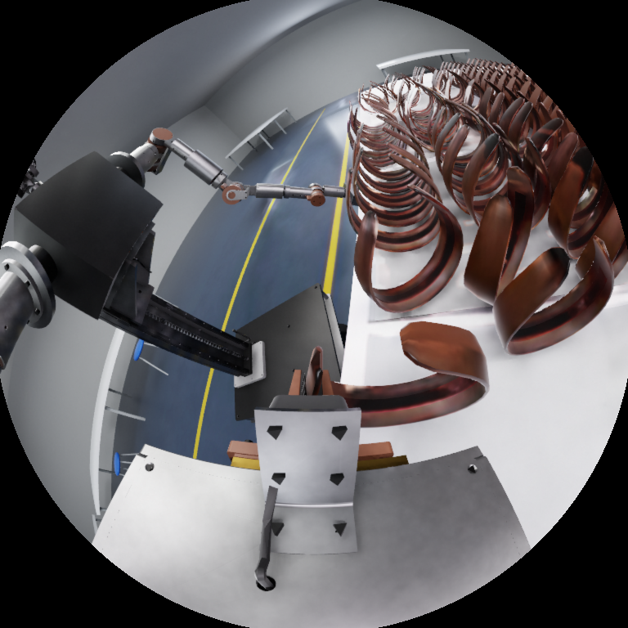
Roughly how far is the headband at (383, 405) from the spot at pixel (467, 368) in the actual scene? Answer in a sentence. The direct distance between the headband at (383, 405) and the spot at pixel (467, 368) works out to 12.9 centimetres.
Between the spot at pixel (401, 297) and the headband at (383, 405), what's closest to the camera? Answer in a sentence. Weighing the spot at pixel (401, 297) against the headband at (383, 405) for camera distance, the nearer is the headband at (383, 405).
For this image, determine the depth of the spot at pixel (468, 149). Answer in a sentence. The estimated depth of the spot at pixel (468, 149) from the camera is 31.7 centimetres.
